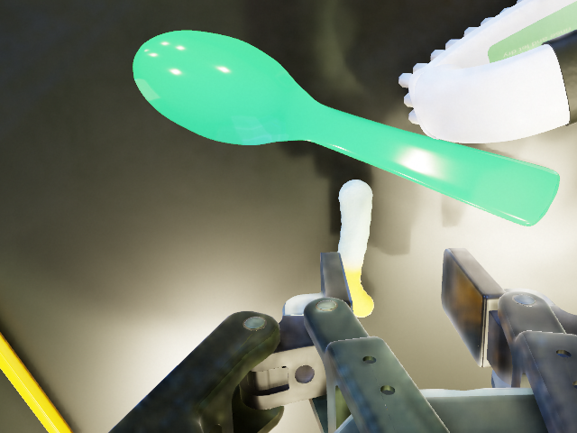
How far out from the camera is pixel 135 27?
16.4 centimetres

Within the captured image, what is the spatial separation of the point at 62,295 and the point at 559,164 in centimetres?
19.7

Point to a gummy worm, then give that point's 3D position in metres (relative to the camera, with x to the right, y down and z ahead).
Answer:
[358, 225], at (0.025, 0.003, 0.176)

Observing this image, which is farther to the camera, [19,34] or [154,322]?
[154,322]

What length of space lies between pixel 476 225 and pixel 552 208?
2.9cm

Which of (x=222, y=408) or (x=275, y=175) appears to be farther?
(x=275, y=175)

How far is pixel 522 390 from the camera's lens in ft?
0.31

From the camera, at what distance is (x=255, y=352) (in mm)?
108

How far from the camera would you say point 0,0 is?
0.529 ft

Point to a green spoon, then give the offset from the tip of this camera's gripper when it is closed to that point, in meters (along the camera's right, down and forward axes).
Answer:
(198, 63), offset (-0.065, -0.071, -0.005)

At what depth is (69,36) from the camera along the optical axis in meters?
0.17

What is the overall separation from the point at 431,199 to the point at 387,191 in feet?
0.06

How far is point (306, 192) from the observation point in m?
0.18

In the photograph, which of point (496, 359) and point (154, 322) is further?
point (154, 322)

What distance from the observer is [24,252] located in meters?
0.19

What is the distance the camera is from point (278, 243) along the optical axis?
0.19 metres

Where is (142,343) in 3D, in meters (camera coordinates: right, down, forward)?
(-0.060, 0.052, 0.202)

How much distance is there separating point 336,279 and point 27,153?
4.71 inches

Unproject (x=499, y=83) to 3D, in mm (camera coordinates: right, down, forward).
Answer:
(49, -31, 113)
